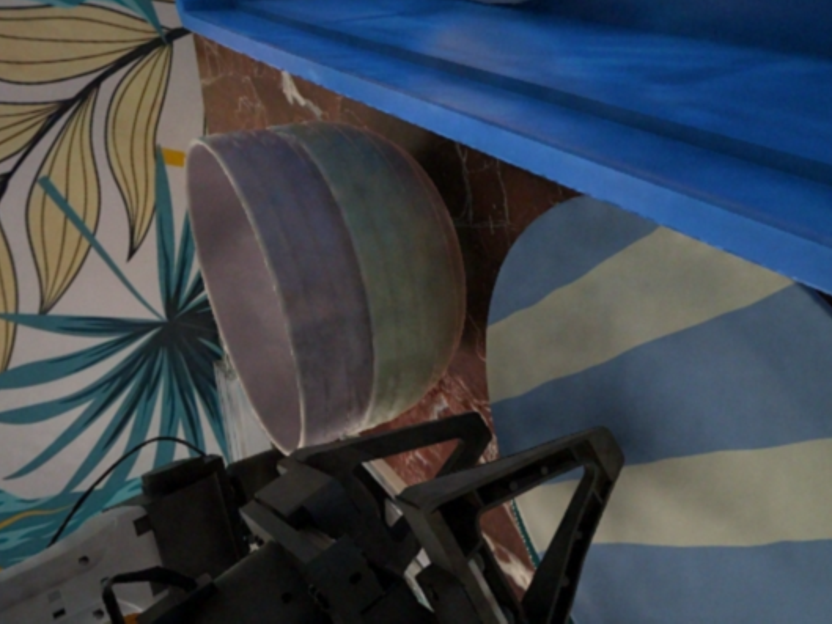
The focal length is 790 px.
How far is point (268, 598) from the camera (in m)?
0.234
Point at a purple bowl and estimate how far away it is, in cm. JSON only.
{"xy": [307, 307], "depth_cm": 30.9}
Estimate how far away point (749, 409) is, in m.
0.218
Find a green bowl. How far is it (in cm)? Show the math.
Pixel: (412, 351)
Endpoints: (347, 122), (418, 402)
Size in the image = √((418 − 347)² + (402 − 122)²) = 289 px
Physical size ≈ 13.2 cm
Distance = focal length × physical size / size in the image = 790 × 13.2 / 289 = 36.1 cm
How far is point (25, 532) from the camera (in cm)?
83.0
